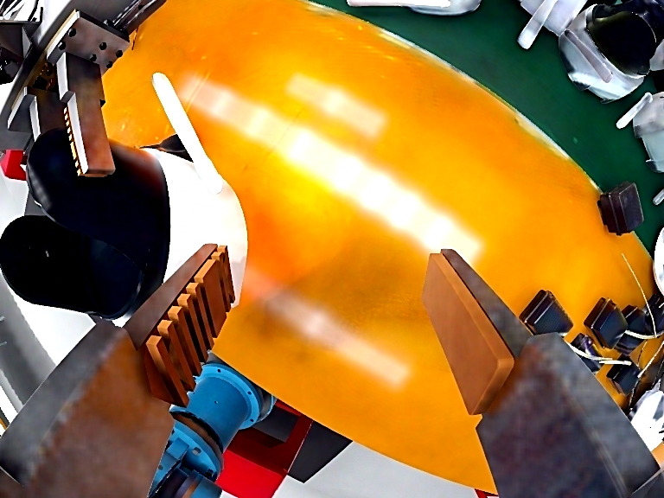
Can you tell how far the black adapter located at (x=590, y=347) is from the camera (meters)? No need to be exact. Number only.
0.23

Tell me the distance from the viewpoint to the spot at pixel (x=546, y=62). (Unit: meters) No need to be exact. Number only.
0.23

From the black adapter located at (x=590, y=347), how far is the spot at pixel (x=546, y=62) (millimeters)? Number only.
344

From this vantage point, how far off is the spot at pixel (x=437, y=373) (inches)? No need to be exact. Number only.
11

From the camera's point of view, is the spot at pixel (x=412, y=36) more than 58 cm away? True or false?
False.

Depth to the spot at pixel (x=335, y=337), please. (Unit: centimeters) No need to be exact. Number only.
30

